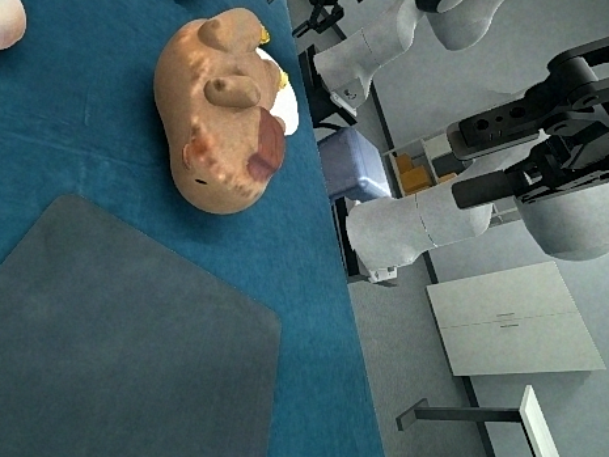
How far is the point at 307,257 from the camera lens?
528mm

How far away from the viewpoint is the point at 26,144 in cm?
23.2

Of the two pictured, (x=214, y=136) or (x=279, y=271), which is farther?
(x=279, y=271)

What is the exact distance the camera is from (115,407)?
238 millimetres

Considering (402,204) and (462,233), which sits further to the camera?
(402,204)

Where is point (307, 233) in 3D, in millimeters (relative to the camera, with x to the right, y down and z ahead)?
(1, 7, 552)

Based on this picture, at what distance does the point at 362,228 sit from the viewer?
0.639 m

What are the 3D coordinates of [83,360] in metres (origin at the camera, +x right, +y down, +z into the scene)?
(-0.165, 0.097, 0.227)

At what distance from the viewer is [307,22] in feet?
1.931

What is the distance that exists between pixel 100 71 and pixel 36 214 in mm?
175

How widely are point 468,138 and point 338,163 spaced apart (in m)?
0.718

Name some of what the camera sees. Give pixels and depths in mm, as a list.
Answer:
- brown toy capybara [208, 121]: 286 mm

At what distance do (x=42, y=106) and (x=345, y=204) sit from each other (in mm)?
534

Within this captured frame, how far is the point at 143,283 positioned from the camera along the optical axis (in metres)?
0.281

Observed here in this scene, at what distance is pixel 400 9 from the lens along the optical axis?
2.361 feet

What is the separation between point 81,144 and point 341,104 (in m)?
0.735

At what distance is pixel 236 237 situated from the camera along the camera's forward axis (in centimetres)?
40.3

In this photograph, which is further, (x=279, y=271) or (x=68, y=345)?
(x=279, y=271)
